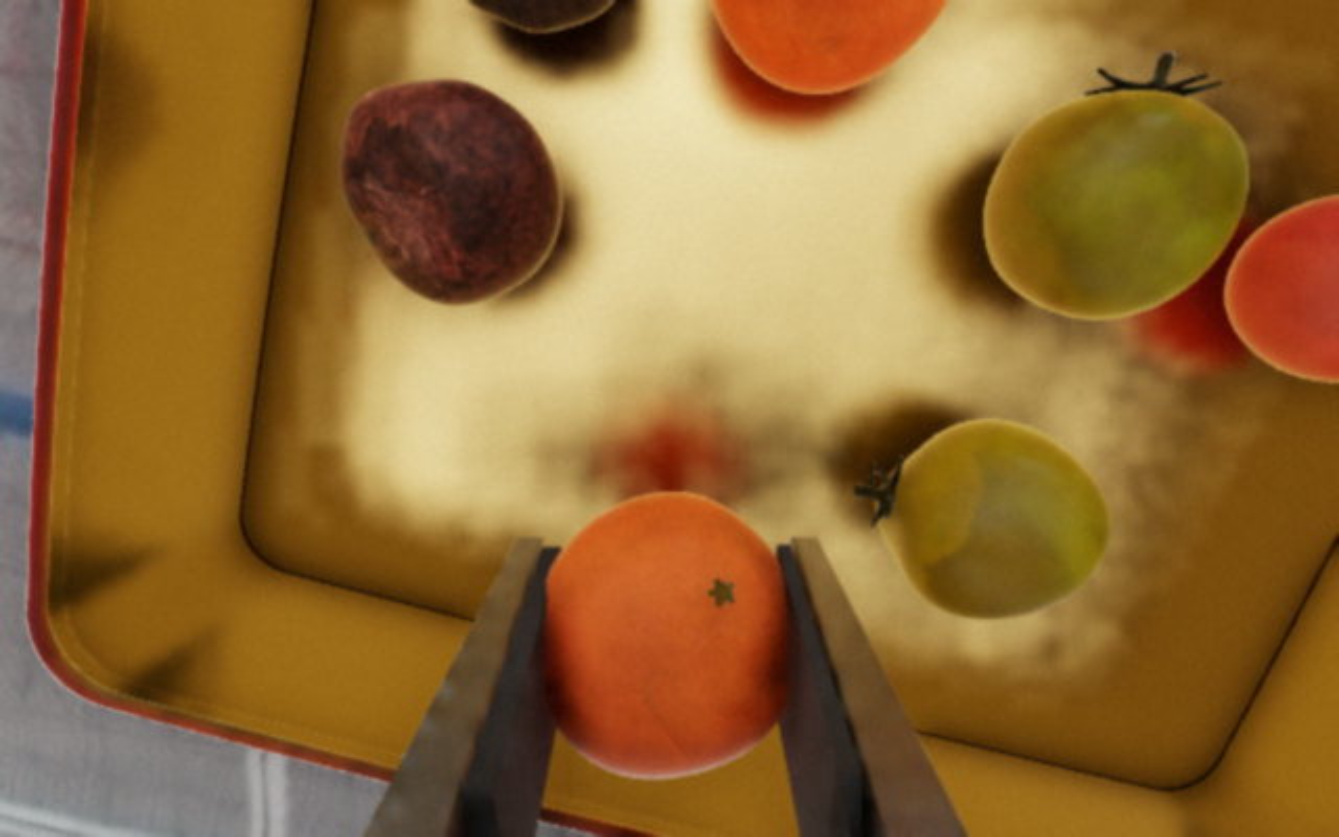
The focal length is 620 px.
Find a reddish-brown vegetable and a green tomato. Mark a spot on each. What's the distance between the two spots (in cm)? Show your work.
Reddish-brown vegetable: at (482, 224), depth: about 9.7 cm
Green tomato: at (1040, 534), depth: about 9.9 cm
Difference in the image plane: about 10.2 cm
Depth difference = 9.9 - 9.7 = 0.2 cm
Straight-line distance = sqrt(difference in the image plane^2 + depth difference^2) = sqrt(10.2^2 + 0.2^2) = 10.2 cm
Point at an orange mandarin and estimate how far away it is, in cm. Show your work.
Position in the image: (622, 589)
Edges: (666, 492), (666, 777)
Apparent size = 777 - 492 = 285 px
True size: about 3.7 cm
Distance from the camera = focal length * true size / apparent size = 620 * 3.7 / 285 = 8.0 cm
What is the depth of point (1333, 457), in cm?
13.5
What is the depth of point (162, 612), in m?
0.11
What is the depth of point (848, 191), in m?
0.12
